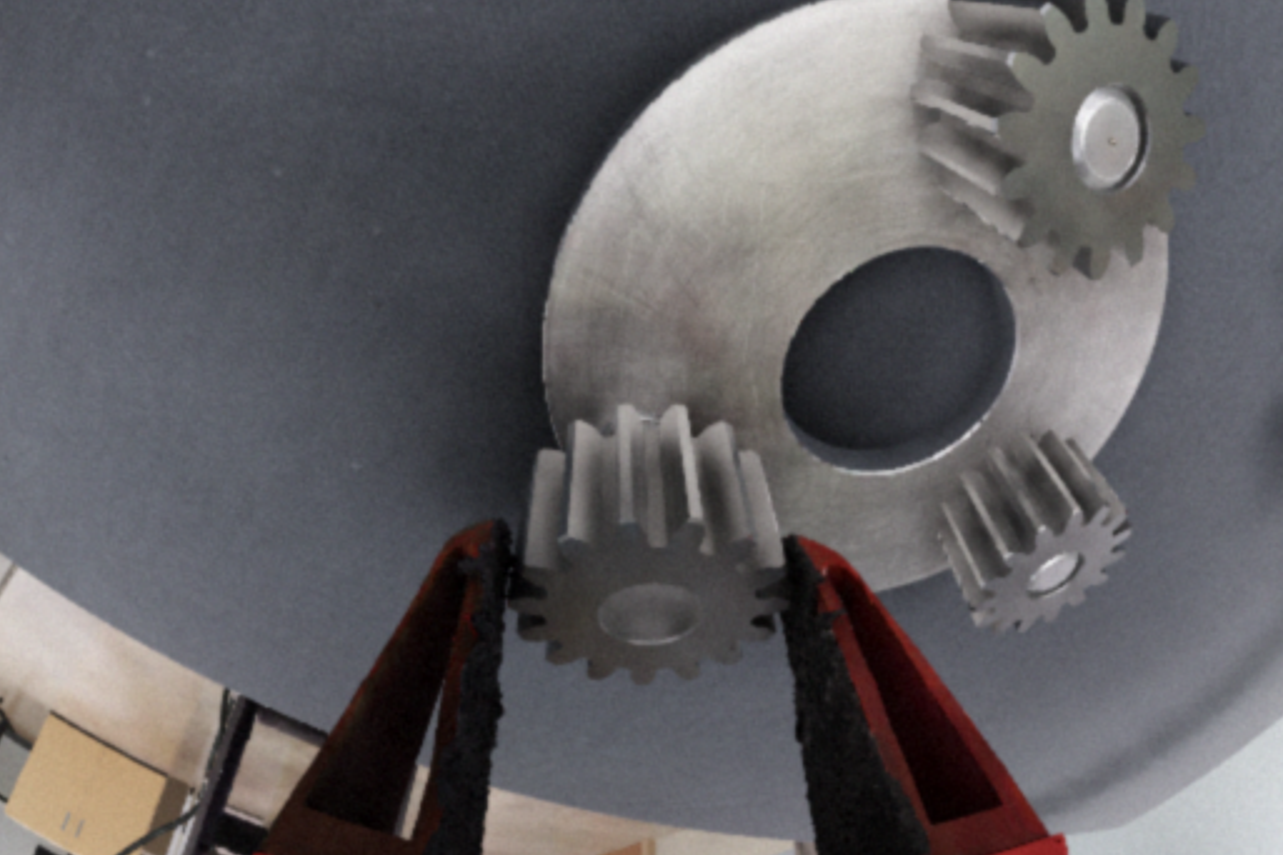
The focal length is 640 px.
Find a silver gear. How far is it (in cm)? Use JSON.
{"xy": [999, 106], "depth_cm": 6.2}
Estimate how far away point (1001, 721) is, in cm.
21.6
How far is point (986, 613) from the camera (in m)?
0.114
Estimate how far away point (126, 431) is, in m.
0.139
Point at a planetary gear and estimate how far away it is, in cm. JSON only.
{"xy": [608, 561], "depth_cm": 8.3}
